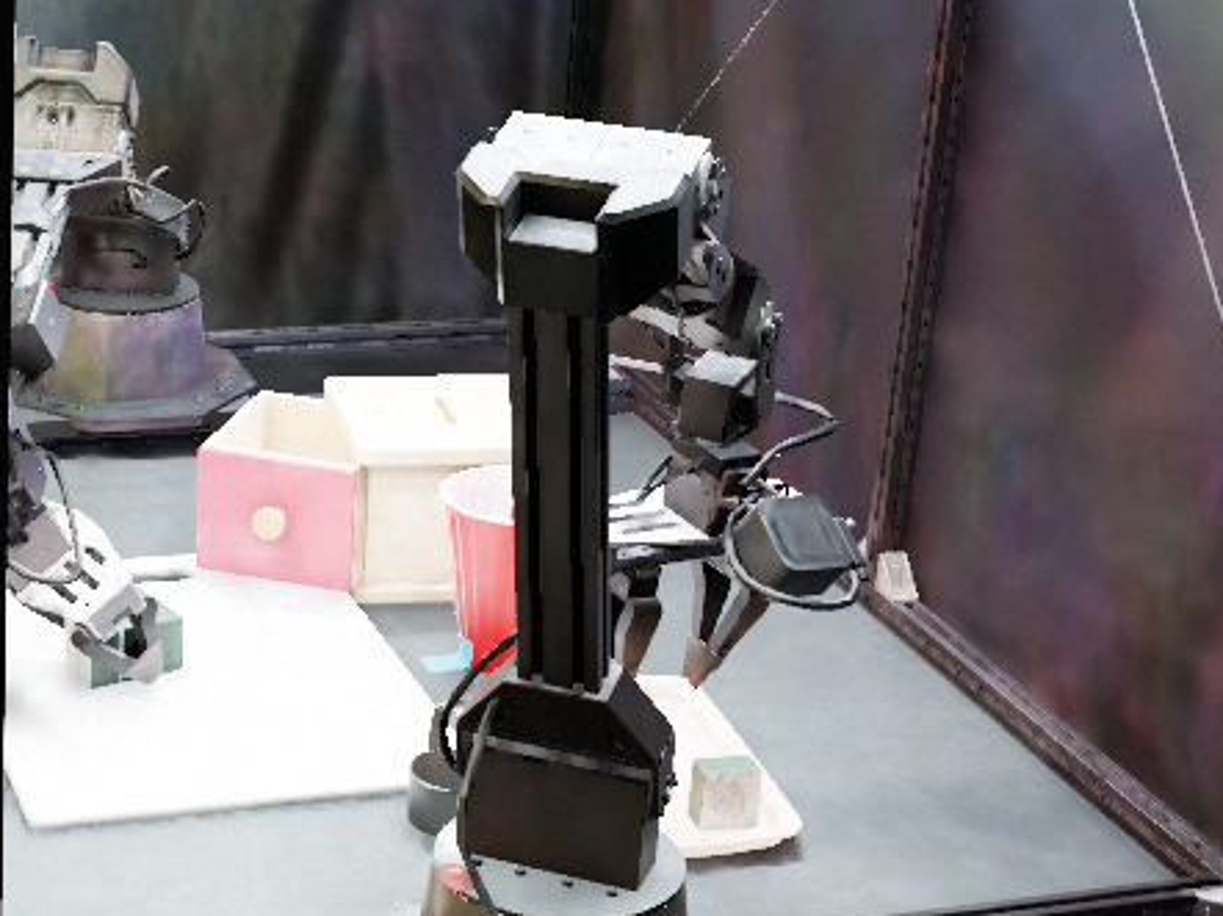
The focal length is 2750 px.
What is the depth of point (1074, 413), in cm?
169.4
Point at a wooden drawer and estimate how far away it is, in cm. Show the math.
Location: (305, 529)
Edge pixels: (199, 484), (364, 495)
Apparent size = sqrt((364 - 199)^2 + (495 - 484)^2) = 165 px
Real size ≈ 11.4 cm
Depth = focal length * real size / apparent size = 2750 * 11.4 / 165 = 190.0 cm
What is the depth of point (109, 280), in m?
2.143
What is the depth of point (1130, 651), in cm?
165.5
